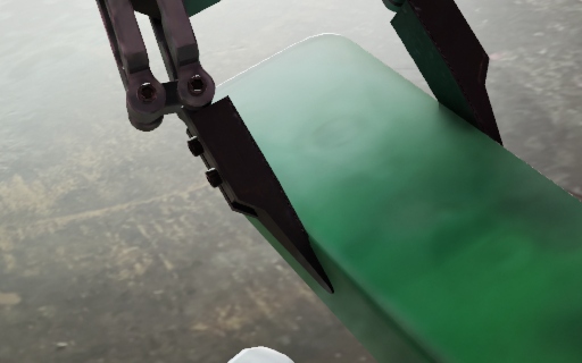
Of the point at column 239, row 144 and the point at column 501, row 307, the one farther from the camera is the point at column 239, row 144.
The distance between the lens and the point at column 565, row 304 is 9.8 in.
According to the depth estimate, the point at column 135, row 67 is 11.4 in from the camera.
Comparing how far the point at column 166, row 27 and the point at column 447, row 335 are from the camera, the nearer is the point at column 447, row 335.
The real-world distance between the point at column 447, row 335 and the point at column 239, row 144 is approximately 3.1 in.
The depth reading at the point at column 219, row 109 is 11.7 in.
